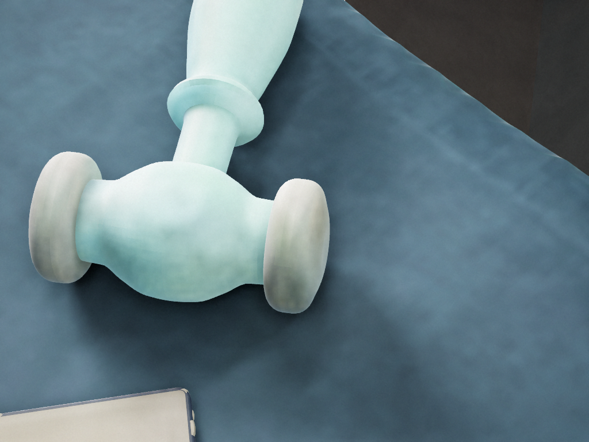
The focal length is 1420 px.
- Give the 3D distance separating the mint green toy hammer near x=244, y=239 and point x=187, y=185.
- approx. 2.0 centimetres
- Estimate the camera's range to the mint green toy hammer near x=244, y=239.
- approx. 36.2 centimetres
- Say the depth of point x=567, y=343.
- approx. 37.0 centimetres
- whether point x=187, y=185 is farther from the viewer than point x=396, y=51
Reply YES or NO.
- NO
